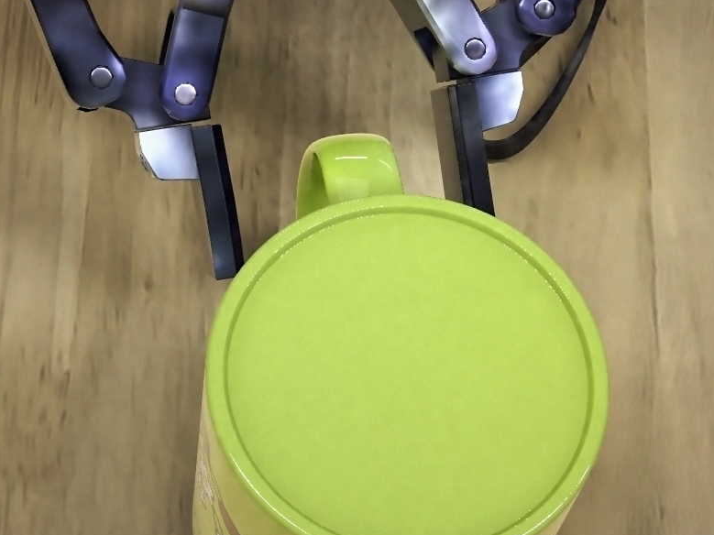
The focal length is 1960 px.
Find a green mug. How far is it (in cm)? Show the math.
Location: (362, 390)
Endpoints: (206, 351), (604, 351)
Apparent size = 604 − 206 = 398 px
True size ≈ 8.3 cm
Depth = focal length × true size / apparent size = 1960 × 8.3 / 398 = 40.9 cm
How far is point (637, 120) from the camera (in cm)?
55.0
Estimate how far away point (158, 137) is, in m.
0.449
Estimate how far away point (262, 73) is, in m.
0.543
